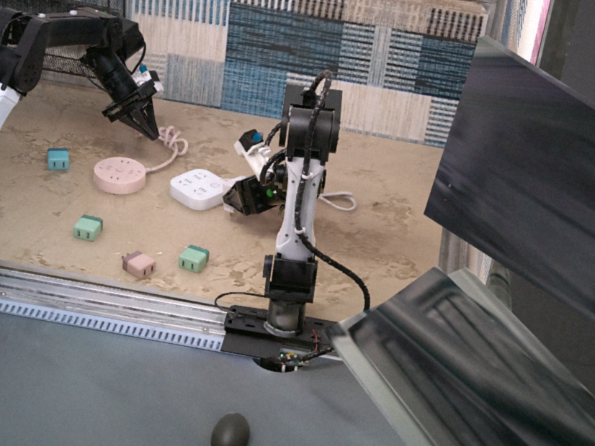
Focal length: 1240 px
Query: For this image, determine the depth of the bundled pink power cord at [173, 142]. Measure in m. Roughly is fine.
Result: Around 2.5 m.
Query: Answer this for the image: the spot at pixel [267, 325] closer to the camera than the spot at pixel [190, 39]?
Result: Yep.
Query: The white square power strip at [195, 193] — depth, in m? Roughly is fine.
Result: Around 2.4 m.
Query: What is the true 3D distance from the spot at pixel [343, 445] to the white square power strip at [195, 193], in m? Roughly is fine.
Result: Around 0.7 m.
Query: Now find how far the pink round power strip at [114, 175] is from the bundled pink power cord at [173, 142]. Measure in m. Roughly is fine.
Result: Around 0.2 m.
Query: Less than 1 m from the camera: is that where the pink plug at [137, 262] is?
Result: Nope.
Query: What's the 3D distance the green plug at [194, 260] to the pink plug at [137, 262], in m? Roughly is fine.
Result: Around 0.1 m.
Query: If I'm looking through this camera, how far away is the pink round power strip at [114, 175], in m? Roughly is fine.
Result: Around 2.4 m.
